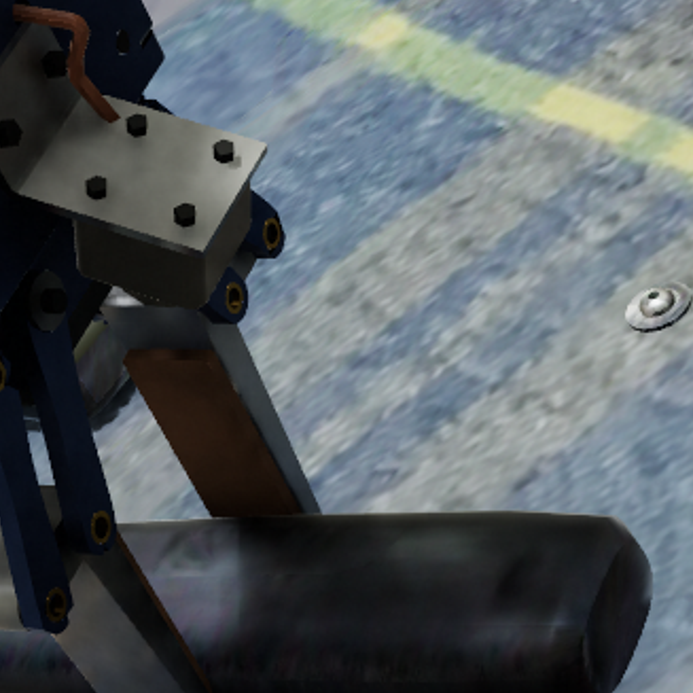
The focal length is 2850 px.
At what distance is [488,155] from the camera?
75.7 centimetres

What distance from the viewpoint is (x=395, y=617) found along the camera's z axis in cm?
52.6

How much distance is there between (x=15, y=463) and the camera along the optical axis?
48.5cm

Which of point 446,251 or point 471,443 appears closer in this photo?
point 471,443

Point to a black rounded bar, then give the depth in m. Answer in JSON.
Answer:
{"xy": [363, 607], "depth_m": 0.532}

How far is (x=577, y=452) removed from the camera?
2.129 feet

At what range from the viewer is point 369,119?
79.8 centimetres

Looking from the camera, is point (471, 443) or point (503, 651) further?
point (471, 443)

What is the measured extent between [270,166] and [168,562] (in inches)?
9.96

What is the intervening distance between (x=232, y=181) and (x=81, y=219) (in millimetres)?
26

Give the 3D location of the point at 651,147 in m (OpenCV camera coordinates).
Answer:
(0.078, -0.051, 0.727)

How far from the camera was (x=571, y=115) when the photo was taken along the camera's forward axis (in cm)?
75.4

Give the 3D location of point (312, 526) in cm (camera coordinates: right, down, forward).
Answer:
(-0.7, 3.5, 55.8)

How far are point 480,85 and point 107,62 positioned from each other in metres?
0.296

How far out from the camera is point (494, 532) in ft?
1.744

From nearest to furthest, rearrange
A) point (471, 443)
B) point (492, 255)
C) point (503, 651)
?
1. point (503, 651)
2. point (471, 443)
3. point (492, 255)

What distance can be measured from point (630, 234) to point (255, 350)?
104 mm

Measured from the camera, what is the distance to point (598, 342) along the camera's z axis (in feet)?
2.218
